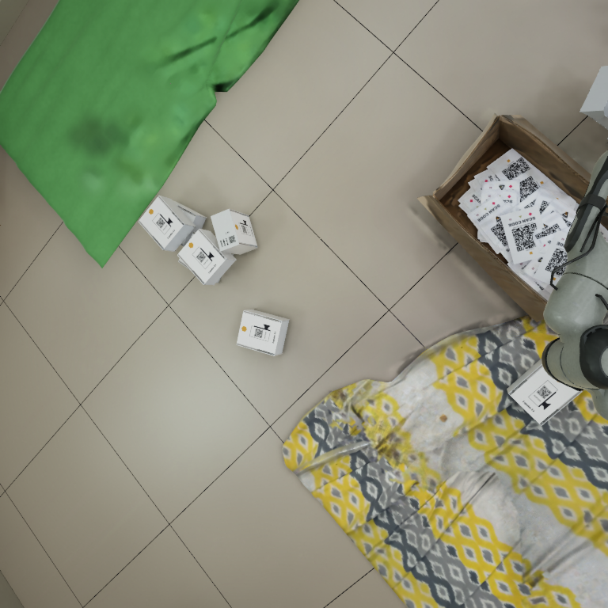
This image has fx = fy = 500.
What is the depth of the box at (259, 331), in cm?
170.2
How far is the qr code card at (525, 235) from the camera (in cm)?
145.1
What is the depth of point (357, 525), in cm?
168.9
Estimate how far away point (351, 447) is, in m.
1.676
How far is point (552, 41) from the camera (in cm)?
146.7
